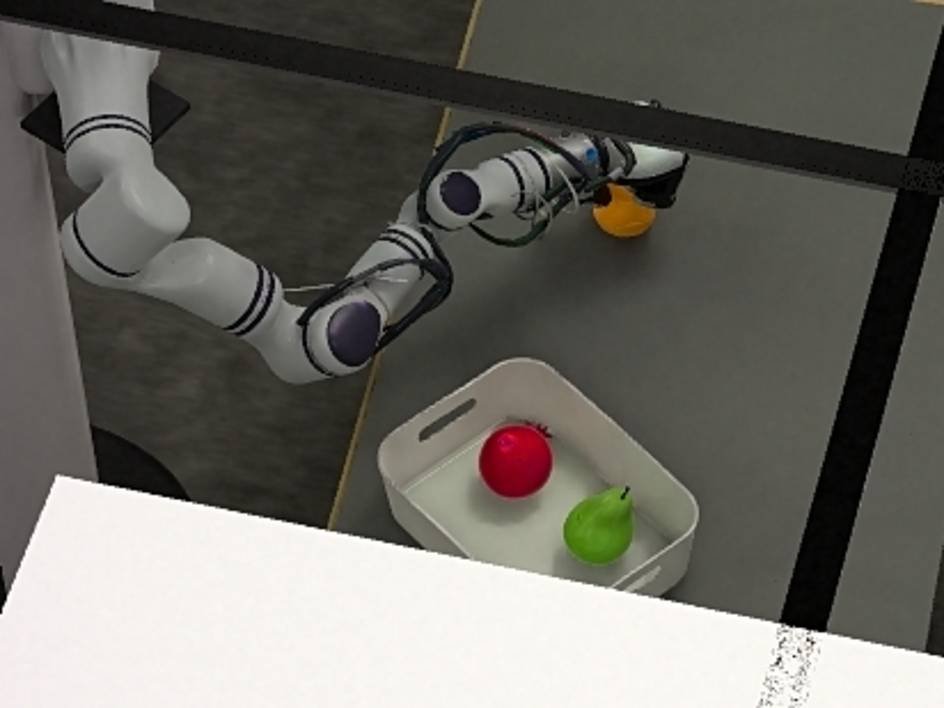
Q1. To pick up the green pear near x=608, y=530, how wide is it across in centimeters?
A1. 7 centimetres

